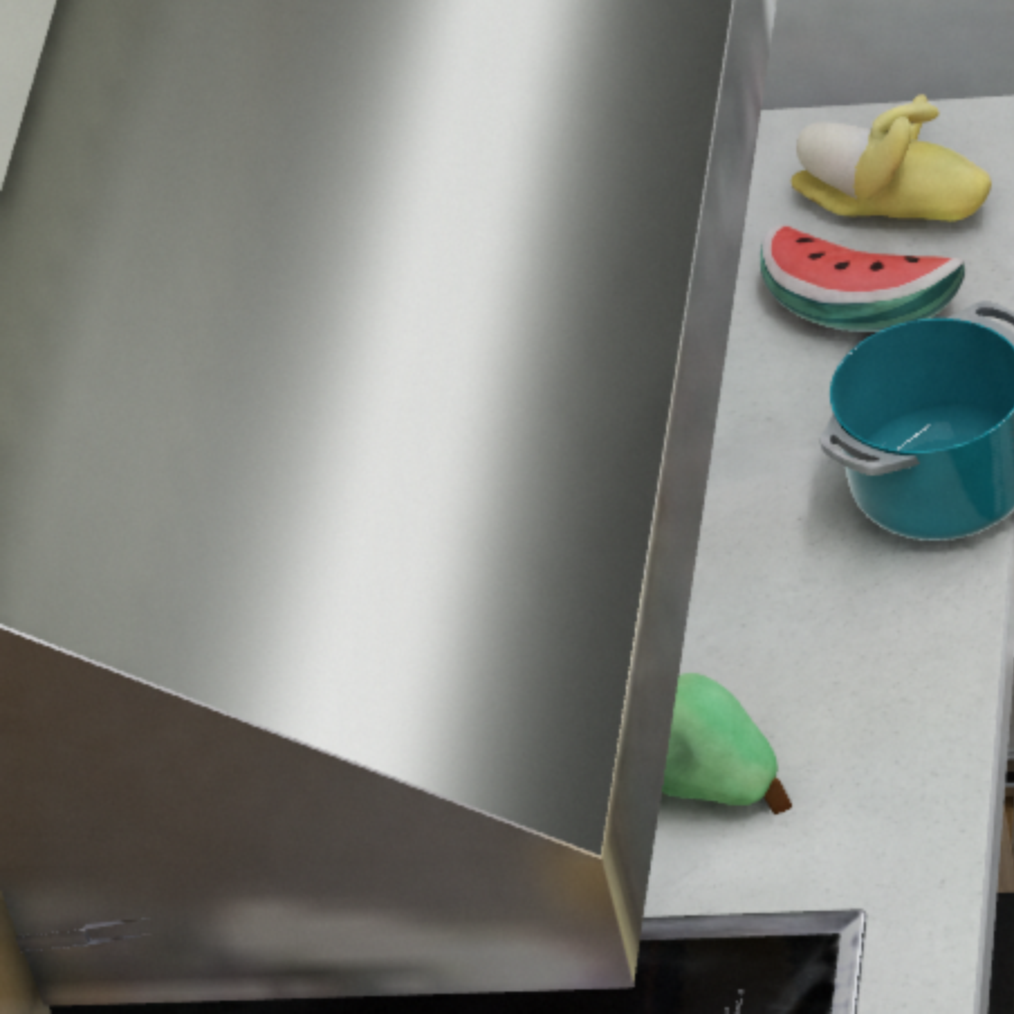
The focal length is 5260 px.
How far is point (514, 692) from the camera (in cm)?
204.0
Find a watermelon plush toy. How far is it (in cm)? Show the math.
Position in the image: (896, 290)
Opposite edges: (760, 267), (948, 303)
Size in pixels = sqrt((948 - 760)^2 + (303 - 267)^2) = 191 px
Physical size: about 12.0 cm
Depth = focal length * physical size / size in pixels = 5260 * 12.0 / 191 = 330.5 cm
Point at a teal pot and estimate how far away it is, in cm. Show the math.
Position in the image: (909, 384)
Opposite edges: (927, 318), (927, 540)
Size in pixels = 540 - 318 = 222 px
Physical size: about 13.2 cm
Depth = focal length * physical size / size in pixels = 5260 * 13.2 / 222 = 312.8 cm
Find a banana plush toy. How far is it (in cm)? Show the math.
Position in the image: (835, 185)
Opposite edges: (796, 149), (968, 160)
Size in pixels = sqrt((968 - 796)^2 + (160 - 149)^2) = 172 px
Physical size: about 10.8 cm
Depth = focal length * physical size / size in pixels = 5260 * 10.8 / 172 = 330.3 cm
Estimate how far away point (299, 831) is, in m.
2.008
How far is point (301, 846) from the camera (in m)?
2.014
